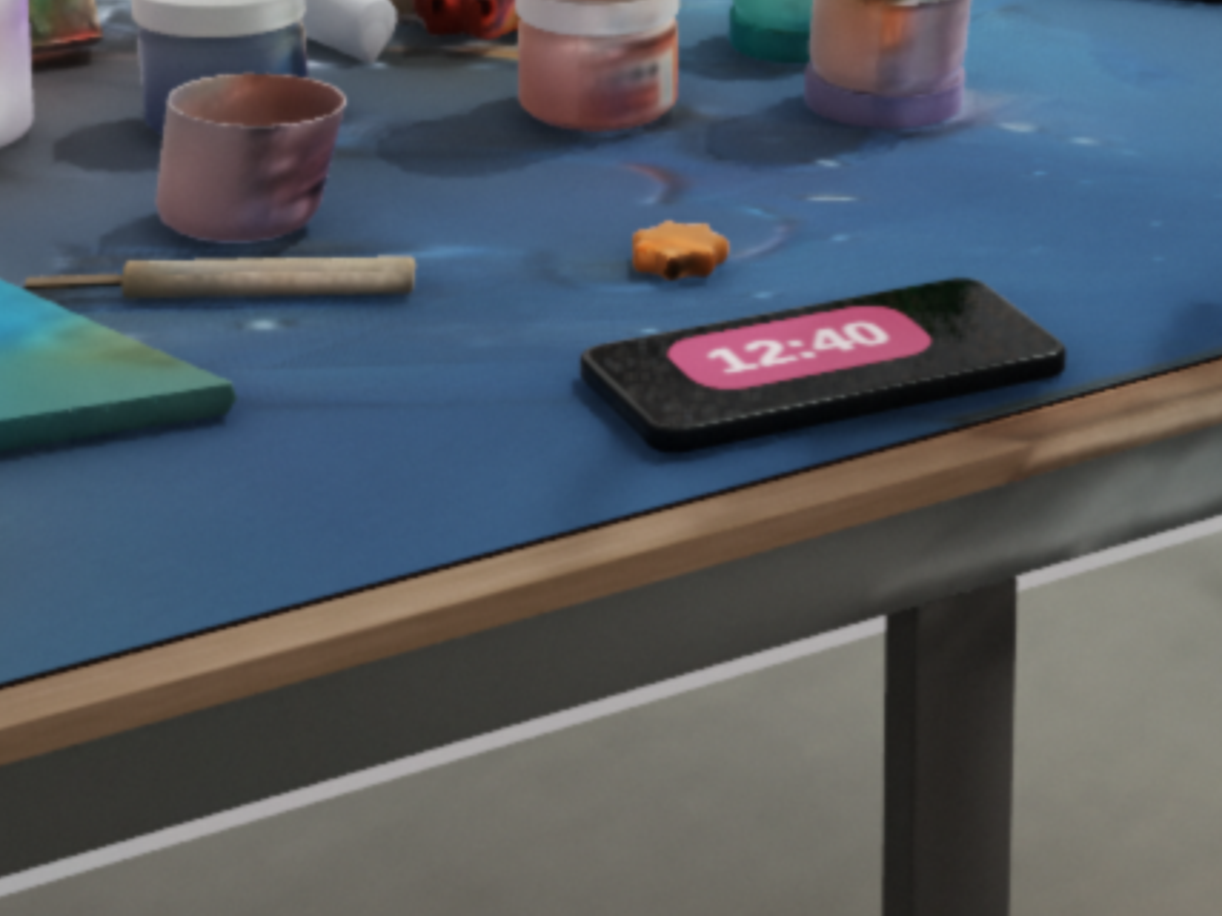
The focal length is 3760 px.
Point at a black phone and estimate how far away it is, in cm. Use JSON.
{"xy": [705, 396], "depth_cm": 121.0}
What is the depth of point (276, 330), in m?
1.28
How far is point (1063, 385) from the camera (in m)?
1.25
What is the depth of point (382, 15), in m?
1.53
